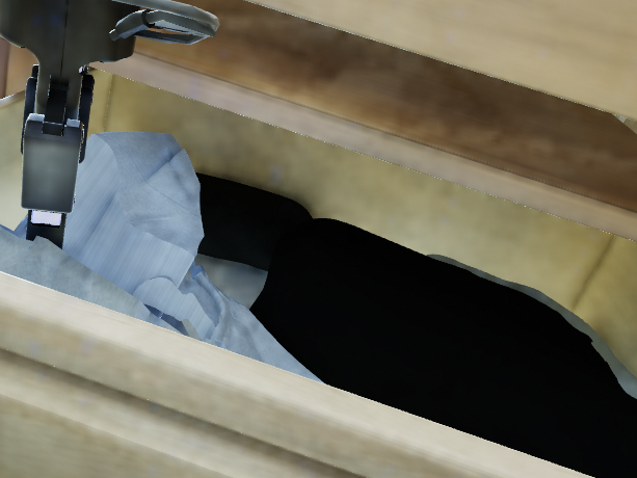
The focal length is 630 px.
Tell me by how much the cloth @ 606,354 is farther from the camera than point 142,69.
9.3 cm
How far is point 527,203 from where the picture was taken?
50.7 cm
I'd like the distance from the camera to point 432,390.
48.3 cm
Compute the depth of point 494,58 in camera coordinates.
39.9 cm
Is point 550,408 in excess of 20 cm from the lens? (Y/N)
Y
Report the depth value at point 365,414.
23.8 cm
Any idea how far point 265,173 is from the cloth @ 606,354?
37.8 cm
